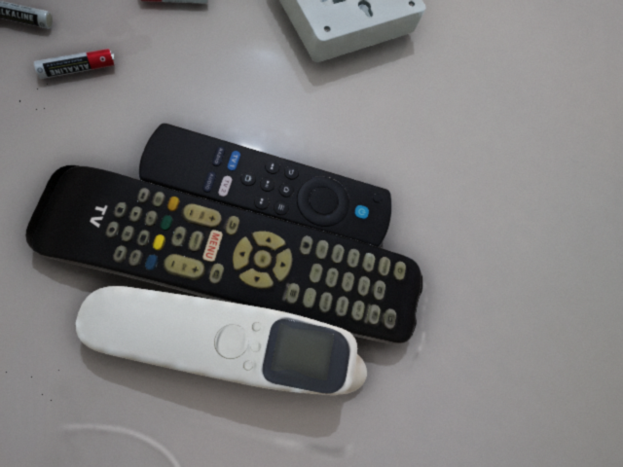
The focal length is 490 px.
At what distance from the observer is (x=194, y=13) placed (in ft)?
1.07

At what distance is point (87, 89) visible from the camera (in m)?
0.29

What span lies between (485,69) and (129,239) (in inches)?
10.56

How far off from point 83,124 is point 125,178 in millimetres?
57

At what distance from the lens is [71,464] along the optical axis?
23.3 cm

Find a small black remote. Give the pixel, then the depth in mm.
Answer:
[339,213], 276 mm

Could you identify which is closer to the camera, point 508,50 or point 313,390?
point 313,390

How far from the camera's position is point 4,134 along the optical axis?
0.28 meters

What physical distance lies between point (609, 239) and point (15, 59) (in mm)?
391

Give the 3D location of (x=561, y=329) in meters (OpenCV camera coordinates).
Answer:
(0.151, 0.058, 0.296)

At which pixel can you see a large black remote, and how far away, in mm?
(122, 231), 251 mm

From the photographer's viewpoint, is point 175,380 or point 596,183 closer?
point 175,380

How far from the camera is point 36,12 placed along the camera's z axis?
0.29m

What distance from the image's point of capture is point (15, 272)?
0.26 metres

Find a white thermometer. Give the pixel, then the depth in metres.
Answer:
(332, 369), 0.231 metres

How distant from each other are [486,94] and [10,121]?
30.4cm

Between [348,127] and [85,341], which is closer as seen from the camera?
[85,341]

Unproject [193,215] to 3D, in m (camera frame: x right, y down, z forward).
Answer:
(-0.063, -0.010, 0.258)

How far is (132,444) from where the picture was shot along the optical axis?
0.24 metres

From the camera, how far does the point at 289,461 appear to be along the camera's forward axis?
0.815 feet
